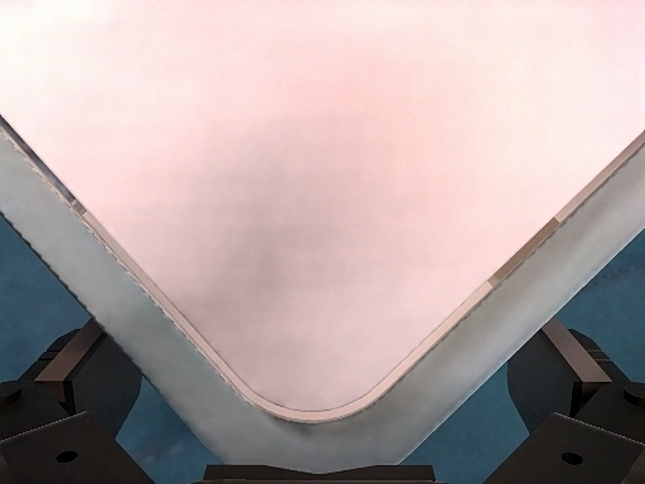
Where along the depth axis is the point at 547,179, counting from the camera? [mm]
115
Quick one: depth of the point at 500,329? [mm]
113
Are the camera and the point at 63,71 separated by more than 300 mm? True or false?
false
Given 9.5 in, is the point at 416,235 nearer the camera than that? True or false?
true
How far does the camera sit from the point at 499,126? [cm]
11.6
